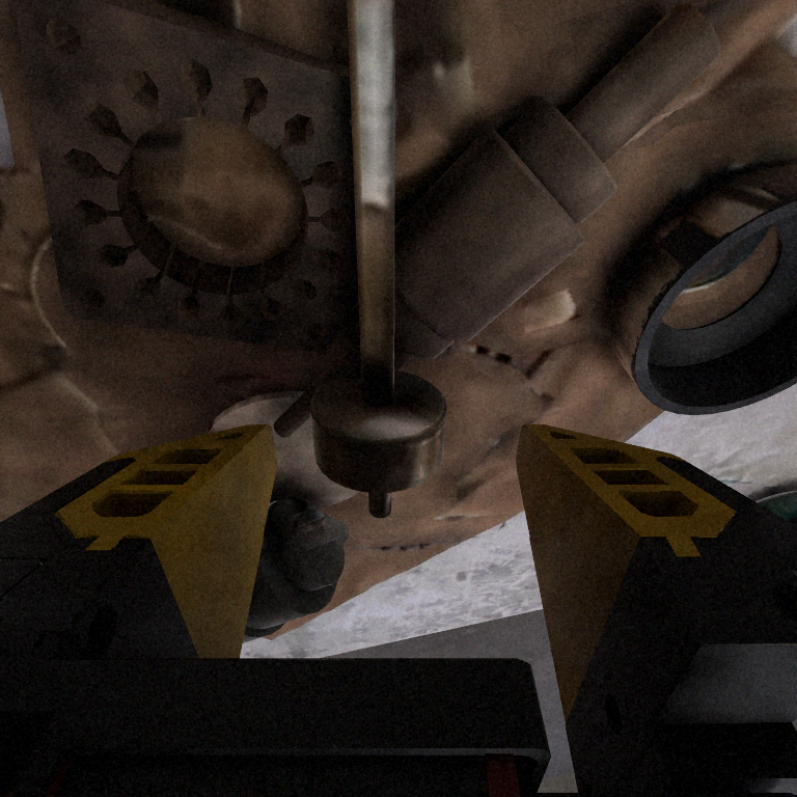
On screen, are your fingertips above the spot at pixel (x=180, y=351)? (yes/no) No.
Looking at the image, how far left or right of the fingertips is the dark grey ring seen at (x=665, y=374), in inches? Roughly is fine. It comes to 4 inches right.
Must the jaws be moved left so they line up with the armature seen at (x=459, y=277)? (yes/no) No.
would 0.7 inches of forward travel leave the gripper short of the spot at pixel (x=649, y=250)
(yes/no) Yes.
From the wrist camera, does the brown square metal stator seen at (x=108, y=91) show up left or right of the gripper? Left, that's it.
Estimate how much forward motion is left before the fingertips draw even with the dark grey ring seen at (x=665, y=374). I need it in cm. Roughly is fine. Still 5 centimetres.
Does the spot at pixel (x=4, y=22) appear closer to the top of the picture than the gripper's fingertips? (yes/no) Yes.
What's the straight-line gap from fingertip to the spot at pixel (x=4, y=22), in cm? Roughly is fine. It's 12 centimetres.
